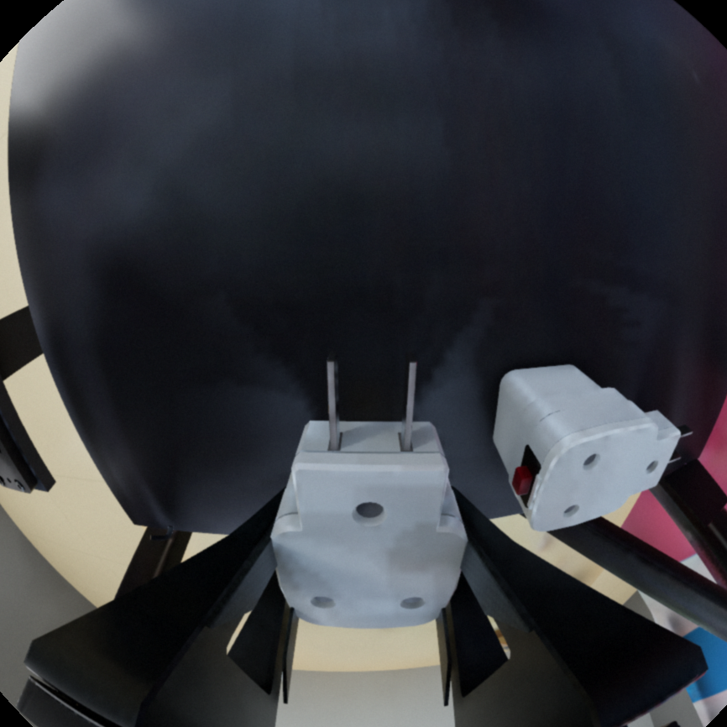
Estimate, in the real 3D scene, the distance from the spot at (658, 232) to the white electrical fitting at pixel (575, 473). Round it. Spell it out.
four inches
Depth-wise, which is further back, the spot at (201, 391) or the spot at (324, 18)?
the spot at (201, 391)
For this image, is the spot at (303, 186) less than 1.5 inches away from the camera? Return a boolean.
false
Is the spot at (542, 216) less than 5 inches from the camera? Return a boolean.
true
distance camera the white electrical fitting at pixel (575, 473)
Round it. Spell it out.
three inches
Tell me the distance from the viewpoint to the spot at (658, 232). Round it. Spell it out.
four inches
